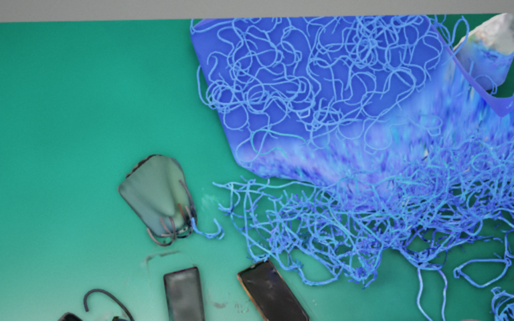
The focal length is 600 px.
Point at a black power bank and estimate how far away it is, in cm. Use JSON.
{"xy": [177, 298], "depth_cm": 118.3}
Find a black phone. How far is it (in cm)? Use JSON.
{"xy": [273, 305], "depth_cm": 122.0}
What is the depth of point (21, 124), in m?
1.32
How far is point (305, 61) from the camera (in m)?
1.35
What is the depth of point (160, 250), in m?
1.25
